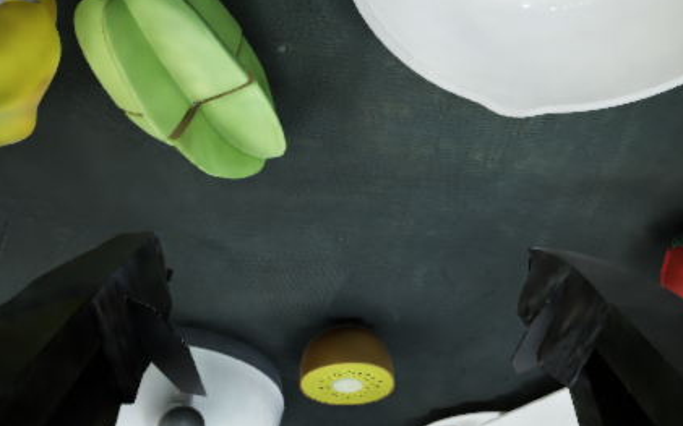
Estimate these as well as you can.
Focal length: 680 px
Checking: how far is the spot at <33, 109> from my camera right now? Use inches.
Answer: 7.6 inches
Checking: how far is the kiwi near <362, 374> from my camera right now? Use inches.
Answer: 12.4 inches
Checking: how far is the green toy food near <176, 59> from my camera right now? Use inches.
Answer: 6.9 inches
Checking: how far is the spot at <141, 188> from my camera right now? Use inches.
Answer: 10.2 inches
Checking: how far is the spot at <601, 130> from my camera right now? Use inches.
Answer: 9.3 inches
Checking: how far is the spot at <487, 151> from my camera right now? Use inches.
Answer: 9.6 inches
